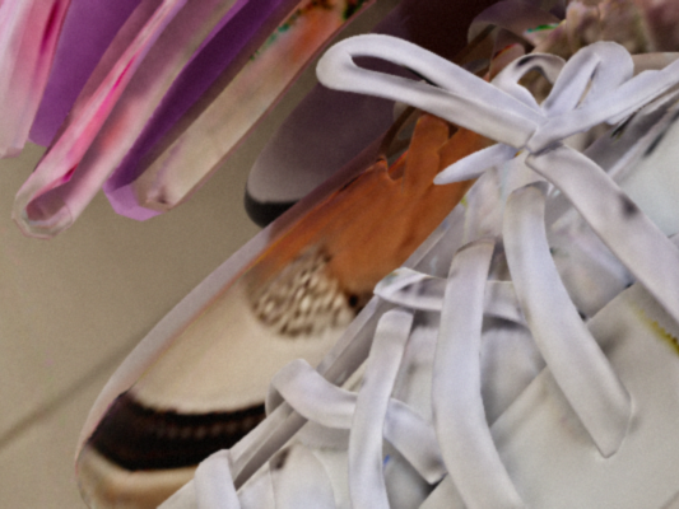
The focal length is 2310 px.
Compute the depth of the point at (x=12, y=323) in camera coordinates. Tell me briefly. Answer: Roughly 50.5 cm.
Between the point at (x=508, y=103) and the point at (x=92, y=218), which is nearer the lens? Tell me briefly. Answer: Should be the point at (x=508, y=103).
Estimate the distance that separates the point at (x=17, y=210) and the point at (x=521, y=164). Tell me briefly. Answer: approx 6.8 cm
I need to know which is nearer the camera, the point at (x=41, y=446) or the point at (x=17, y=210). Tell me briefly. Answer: The point at (x=17, y=210) is in front.
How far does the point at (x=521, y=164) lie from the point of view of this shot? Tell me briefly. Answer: Its depth is about 29.7 cm.
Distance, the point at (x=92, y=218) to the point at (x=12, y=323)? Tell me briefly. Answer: Approximately 3.1 cm.
